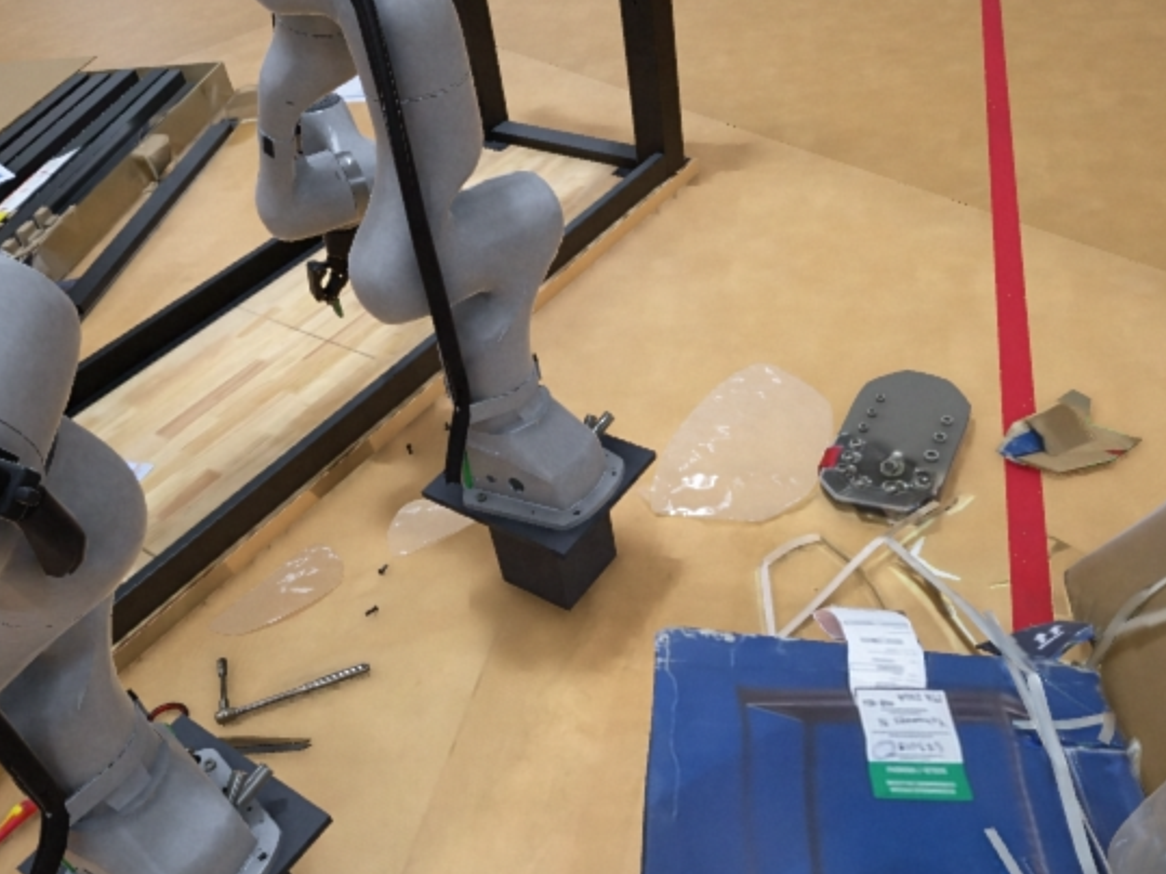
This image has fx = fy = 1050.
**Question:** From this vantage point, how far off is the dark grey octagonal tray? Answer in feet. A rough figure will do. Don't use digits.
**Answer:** five feet

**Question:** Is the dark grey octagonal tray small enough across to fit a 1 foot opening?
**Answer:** yes

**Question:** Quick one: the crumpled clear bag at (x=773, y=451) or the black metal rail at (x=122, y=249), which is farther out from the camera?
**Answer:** the black metal rail

